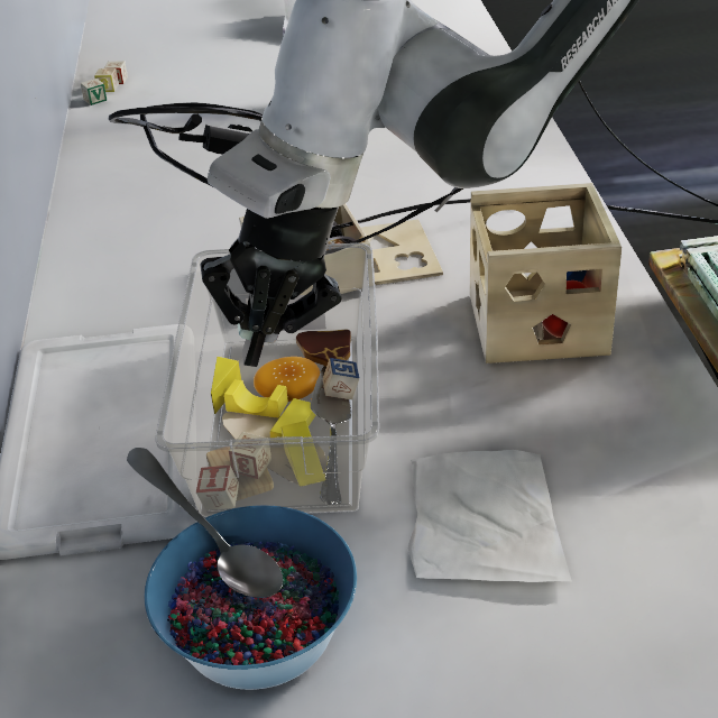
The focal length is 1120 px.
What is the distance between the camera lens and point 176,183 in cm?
162.0

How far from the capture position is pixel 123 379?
4.068 feet

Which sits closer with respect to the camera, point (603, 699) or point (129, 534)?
point (603, 699)

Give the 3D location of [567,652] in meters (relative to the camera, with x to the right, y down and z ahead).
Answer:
(0.173, 0.244, 0.931)

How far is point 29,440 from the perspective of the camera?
116.6cm

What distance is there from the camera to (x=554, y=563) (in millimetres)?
998

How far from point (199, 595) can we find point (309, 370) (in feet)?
1.116

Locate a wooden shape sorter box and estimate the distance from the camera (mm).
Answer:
[507, 330], 1219 mm

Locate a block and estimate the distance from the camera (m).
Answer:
(342, 373), 1.182 m

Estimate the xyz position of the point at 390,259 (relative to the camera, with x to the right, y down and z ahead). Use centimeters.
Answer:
(4.0, -12.6, 141.7)

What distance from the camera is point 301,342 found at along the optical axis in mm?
1267

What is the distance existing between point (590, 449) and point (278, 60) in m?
0.508

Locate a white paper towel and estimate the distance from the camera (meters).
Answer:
[499, 515], 1.052 meters

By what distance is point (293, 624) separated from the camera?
3.000ft

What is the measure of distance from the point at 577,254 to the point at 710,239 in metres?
0.514

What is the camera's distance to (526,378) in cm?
122.2

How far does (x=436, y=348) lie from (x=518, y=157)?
1.407 ft

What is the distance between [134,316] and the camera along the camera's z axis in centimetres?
135.4

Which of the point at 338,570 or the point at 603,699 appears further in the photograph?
the point at 338,570

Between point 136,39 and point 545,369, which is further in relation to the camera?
point 136,39

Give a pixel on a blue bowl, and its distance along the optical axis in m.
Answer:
(258, 523), 0.996 m
